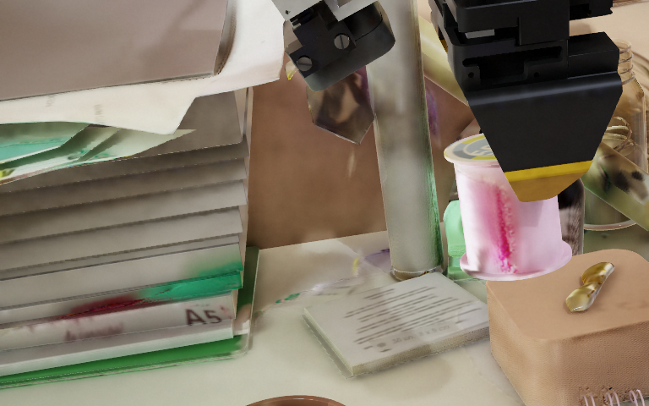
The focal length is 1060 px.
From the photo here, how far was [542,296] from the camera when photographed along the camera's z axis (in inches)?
24.10

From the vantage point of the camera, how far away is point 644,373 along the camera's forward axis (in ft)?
1.903

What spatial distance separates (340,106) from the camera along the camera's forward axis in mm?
701

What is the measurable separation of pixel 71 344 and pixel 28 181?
0.406 feet

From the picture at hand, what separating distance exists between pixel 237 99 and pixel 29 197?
0.149 metres

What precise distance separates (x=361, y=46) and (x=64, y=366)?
376 millimetres

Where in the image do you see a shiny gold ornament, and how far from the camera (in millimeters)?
[598,271], 617 millimeters

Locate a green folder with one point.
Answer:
[247,300]

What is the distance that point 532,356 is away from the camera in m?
0.574

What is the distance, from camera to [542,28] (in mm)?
398

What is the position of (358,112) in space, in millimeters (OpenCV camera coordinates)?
(23, -61, 714)

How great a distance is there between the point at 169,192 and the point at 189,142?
0.181ft

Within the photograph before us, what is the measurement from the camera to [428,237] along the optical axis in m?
0.751

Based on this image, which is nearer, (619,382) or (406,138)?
(619,382)

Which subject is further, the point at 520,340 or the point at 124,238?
the point at 124,238

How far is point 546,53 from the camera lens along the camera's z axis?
413 millimetres

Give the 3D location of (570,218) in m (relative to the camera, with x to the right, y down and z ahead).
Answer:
(0.158, 0.010, 0.681)

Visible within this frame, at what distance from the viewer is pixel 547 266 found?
477 millimetres

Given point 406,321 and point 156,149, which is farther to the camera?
point 406,321
